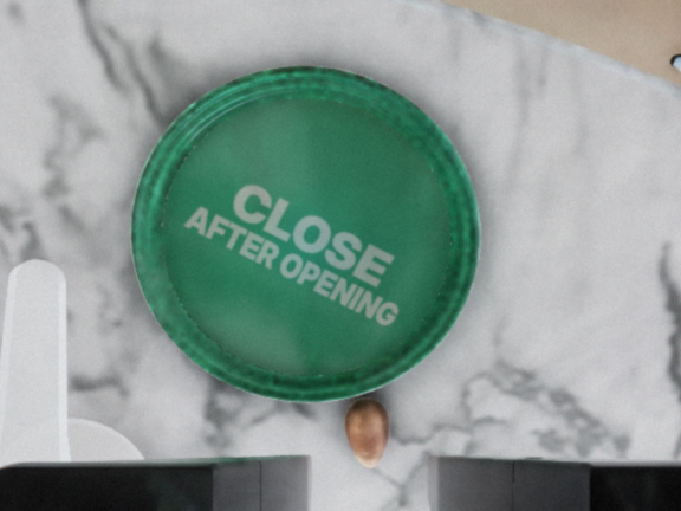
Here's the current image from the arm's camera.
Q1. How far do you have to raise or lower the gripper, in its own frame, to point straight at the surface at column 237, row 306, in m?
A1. 0.038 m up

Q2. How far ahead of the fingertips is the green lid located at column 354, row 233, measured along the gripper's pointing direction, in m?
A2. 0.007 m

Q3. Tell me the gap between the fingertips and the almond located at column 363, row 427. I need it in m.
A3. 0.019 m

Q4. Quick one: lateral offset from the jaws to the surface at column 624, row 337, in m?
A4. 0.071 m right

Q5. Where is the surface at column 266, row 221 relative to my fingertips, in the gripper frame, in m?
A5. 0.026 m left; 0.060 m up; 0.006 m forward

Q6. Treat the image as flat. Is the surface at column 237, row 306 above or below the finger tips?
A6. Above

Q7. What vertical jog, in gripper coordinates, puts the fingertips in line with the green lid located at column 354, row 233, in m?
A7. 0.057 m up

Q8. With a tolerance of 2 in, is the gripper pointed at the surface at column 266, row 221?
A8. No

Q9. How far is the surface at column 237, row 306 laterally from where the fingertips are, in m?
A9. 0.034 m left

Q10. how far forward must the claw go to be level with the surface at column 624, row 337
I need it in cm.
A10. 1.8 cm

